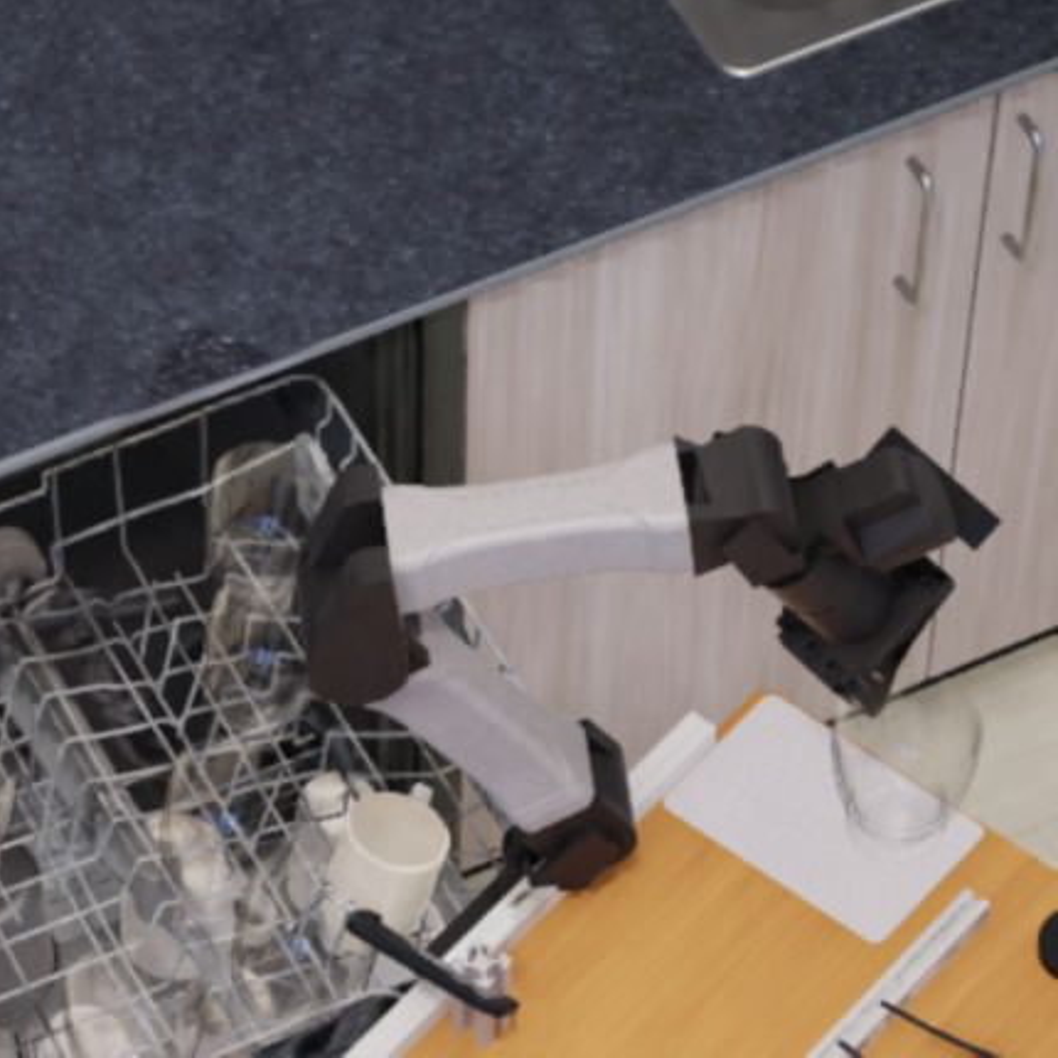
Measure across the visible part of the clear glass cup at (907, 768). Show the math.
True span ≈ 12.8 cm
Opposite edges: (907, 667), (907, 863)
Span in pixels = 863 - 667 = 196 px
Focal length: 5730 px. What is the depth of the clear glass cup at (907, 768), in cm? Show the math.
Distance = focal length × true span / span in pixels = 5730 × 12.8 / 196 = 374.2 cm
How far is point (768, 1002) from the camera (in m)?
3.640
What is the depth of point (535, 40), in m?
4.020
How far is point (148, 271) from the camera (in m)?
3.902
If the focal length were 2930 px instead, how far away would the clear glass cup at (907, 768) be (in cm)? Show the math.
Distance = focal length × true span / span in pixels = 2930 × 12.8 / 196 = 191.3 cm
